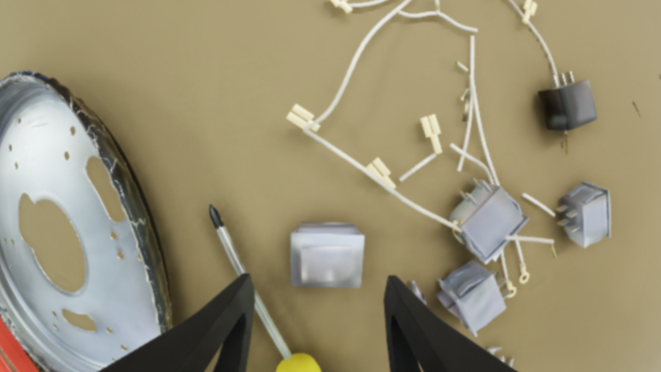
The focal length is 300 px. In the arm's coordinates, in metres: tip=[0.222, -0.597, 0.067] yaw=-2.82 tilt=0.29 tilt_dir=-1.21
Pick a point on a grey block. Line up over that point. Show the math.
Grey block: at (339, 259)
Spot straight below the gripper: (320, 273)
Offset right in the picture ≈ 0.008 m
Offset up in the picture ≈ 0.006 m
Picture right, in the arm's axes = (cos(yaw), sin(yaw)) = (cos(-2.82), sin(-2.82)) = (-0.949, -0.316)
Picture up, in the arm's axes = (-sin(yaw), cos(yaw)) = (0.316, -0.949)
Move = offset right × picture right + offset up × picture up = 0.008 × (-0.949, -0.316) + 0.006 × (0.316, -0.949) = (-0.006, -0.008) m
Goal = tip + move = (0.222, -0.597) + (-0.006, -0.008) = (0.216, -0.605) m
Distance to move = √((-0.006)² + (-0.008)²) = 0.010 m
Lined up before moving (within 0.02 m)? 0.010 < 0.02, so yes
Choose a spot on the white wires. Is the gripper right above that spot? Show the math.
White wires: at (294, 118)
Spot straight below the gripper: (320, 273)
Offset right in the picture ≈ -0.011 m
Offset up in the picture ≈ 0.063 m
Picture right, in the arm's axes = (cos(yaw), sin(yaw)) = (cos(-2.82), sin(-2.82)) = (-0.949, -0.316)
Picture up, in the arm's axes = (-sin(yaw), cos(yaw)) = (0.316, -0.949)
Move = offset right × picture right + offset up × picture up = -0.011 × (-0.949, -0.316) + 0.063 × (0.316, -0.949) = (0.030, -0.056) m
Goal = tip + move = (0.222, -0.597) + (0.030, -0.056) = (0.252, -0.653) m
Distance to move = √(0.030² + (-0.056)²) = 0.064 m
Lined up (within 0.02 m)? 0.064 ≥ 0.02, so no
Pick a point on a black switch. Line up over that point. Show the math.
Black switch: at (574, 108)
Spot straight below the gripper: (320, 273)
Offset right in the picture ≈ 0.124 m
Offset up in the picture ≈ 0.077 m
Picture right, in the arm's axes = (cos(yaw), sin(yaw)) = (cos(-2.82), sin(-2.82)) = (-0.949, -0.316)
Picture up, in the arm's axes = (-sin(yaw), cos(yaw)) = (0.316, -0.949)
Move = offset right × picture right + offset up × picture up = 0.124 × (-0.949, -0.316) + 0.077 × (0.316, -0.949) = (-0.093, -0.112) m
Goal = tip + move = (0.222, -0.597) + (-0.093, -0.112) = (0.129, -0.709) m
Distance to move = √((-0.093)² + (-0.112)²) = 0.146 m
Lined up before moving (within 0.02 m)? 0.146 ≥ 0.02, so no
